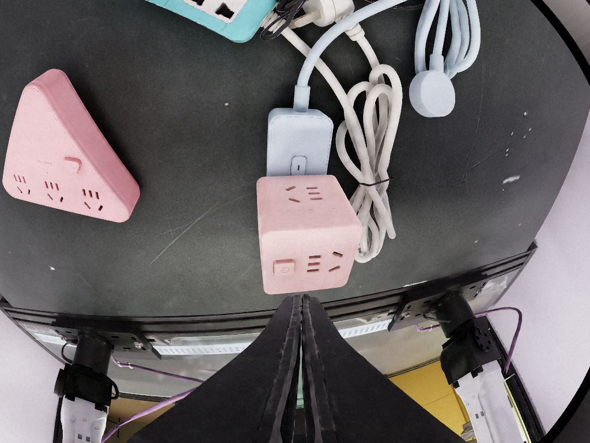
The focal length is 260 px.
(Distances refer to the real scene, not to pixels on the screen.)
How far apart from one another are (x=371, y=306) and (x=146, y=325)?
35.4 cm

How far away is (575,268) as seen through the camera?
0.993 feet

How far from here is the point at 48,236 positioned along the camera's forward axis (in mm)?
203

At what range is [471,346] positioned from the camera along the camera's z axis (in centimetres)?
27.1

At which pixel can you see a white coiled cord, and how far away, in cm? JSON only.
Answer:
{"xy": [346, 107], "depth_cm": 16.7}

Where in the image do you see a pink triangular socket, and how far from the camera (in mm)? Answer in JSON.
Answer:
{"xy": [86, 180], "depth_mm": 144}

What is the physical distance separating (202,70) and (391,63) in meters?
0.143

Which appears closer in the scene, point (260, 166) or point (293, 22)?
point (293, 22)

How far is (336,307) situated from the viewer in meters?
0.362

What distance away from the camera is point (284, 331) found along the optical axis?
0.064m

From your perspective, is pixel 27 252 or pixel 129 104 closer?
pixel 129 104

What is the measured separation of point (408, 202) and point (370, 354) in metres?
0.429

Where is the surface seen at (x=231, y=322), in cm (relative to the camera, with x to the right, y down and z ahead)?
(-9.1, 14.5, 34.2)

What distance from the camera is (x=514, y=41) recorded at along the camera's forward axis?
0.147 meters

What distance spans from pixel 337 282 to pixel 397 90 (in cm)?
13.9

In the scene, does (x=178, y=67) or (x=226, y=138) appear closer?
(x=178, y=67)

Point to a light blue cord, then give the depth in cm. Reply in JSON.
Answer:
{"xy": [370, 9], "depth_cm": 11.0}

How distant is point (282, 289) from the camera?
0.170 metres

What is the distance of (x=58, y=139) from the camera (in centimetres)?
11.5

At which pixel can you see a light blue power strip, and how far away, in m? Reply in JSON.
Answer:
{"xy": [302, 126], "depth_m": 0.162}

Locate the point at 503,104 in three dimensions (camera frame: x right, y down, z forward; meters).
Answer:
(0.228, -0.127, 0.194)
